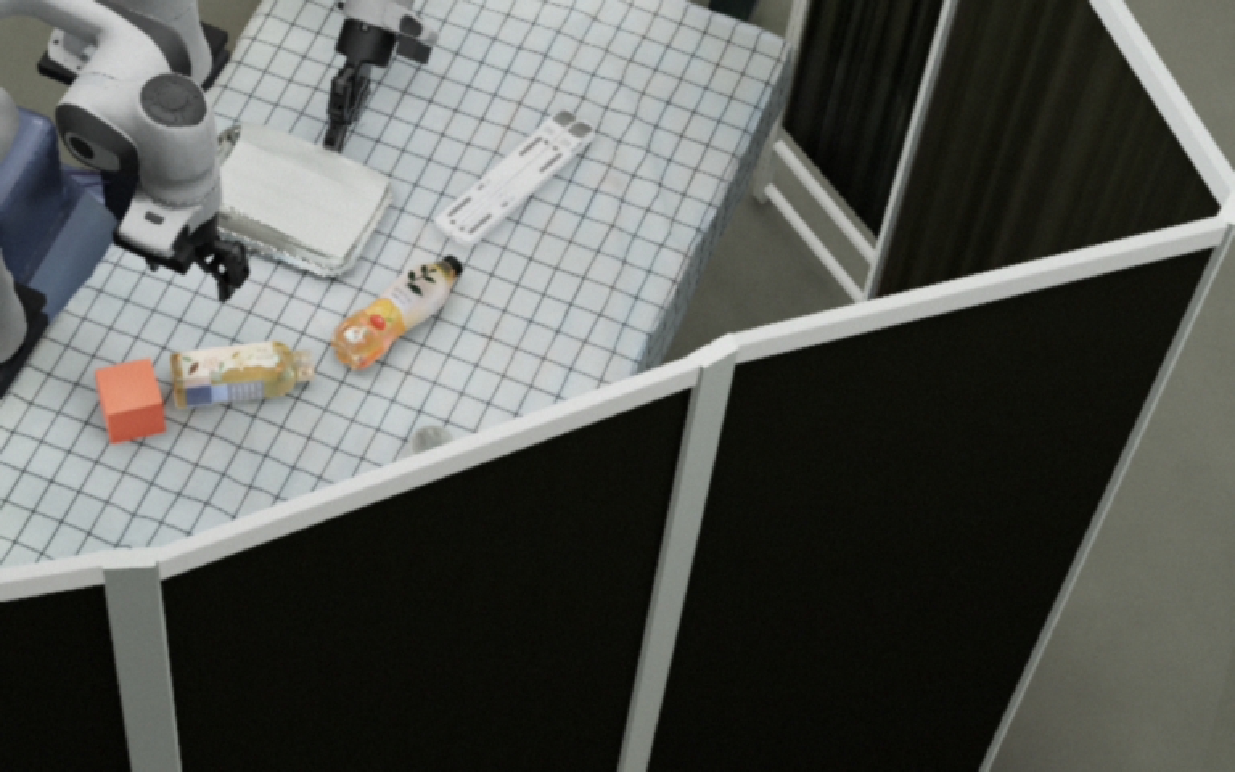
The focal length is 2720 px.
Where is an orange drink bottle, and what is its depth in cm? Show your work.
Location: (389, 309)
Edge pixels: (337, 357), (450, 266)
Size in the image = √((450 − 337)² + (357 − 266)²) = 145 px
Actual size ≈ 19.3 cm
Distance from the camera = focal length × actual size / size in the image = 2720 × 19.3 / 145 = 362.0 cm
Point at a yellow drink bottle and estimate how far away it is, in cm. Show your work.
Location: (205, 373)
Edge pixels: (172, 380), (299, 365)
Size in the image = √((299 − 172)² + (380 − 365)²) = 128 px
Actual size ≈ 16.1 cm
Distance from the camera = focal length × actual size / size in the image = 2720 × 16.1 / 128 = 342.1 cm
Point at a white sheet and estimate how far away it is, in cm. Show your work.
Location: (344, 198)
Edge pixels: (231, 152), (367, 221)
Size in the image = √((367 − 231)² + (221 − 152)²) = 153 px
Actual size ≈ 21.4 cm
Distance from the camera = focal length × actual size / size in the image = 2720 × 21.4 / 153 = 380.4 cm
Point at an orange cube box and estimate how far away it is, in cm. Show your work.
Location: (134, 415)
Edge pixels: (121, 363), (138, 437)
Size in the image = √((138 − 121)² + (437 − 363)²) = 76 px
Actual size ≈ 9.5 cm
Distance from the camera = focal length × actual size / size in the image = 2720 × 9.5 / 76 = 340.0 cm
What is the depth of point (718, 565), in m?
2.69
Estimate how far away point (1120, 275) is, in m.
2.48
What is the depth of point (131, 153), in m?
2.93
